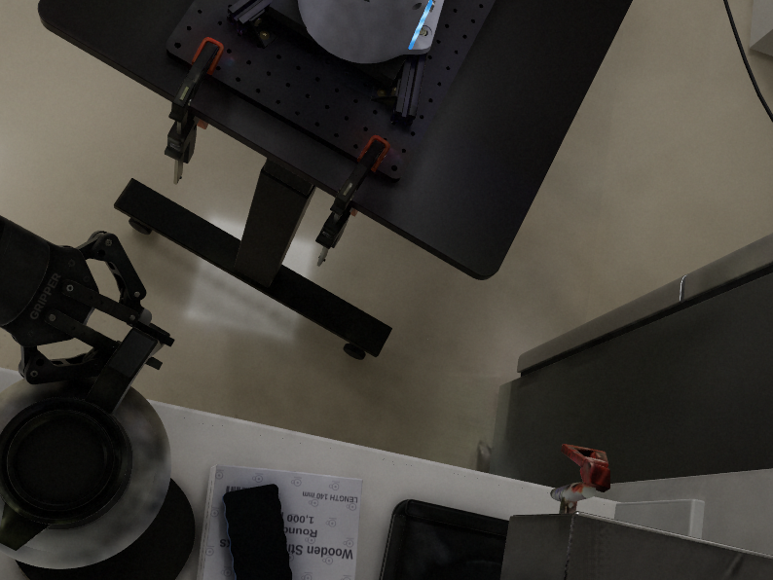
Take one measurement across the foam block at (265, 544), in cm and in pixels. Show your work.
Physical size ≈ 5.3 cm
Edges: (229, 550), (287, 541)
Size in pixels = √((287 − 229)² + (550 − 541)²) = 59 px
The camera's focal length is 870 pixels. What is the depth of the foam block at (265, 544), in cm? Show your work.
Distance from the camera = focal length × physical size ÷ size in pixels = 870 × 5.3 ÷ 59 = 78.2 cm
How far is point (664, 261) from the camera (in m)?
2.100
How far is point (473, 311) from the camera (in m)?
1.944
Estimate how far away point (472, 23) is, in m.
1.072
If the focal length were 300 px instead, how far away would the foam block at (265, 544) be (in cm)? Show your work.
Distance from the camera = focal length × physical size ÷ size in pixels = 300 × 5.3 ÷ 59 = 26.9 cm
